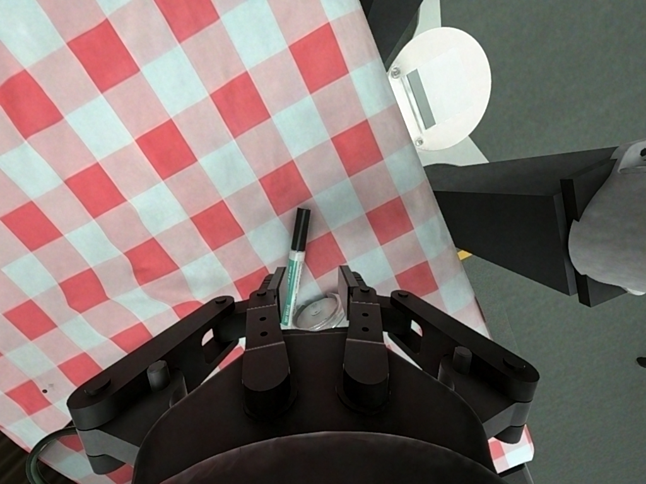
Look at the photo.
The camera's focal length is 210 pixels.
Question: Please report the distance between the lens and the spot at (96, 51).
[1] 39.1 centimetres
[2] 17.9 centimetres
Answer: [2]

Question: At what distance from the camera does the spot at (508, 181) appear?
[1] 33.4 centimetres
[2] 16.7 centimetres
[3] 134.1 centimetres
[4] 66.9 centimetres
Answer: [1]

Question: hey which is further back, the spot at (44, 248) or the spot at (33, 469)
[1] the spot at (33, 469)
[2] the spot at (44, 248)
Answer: [2]

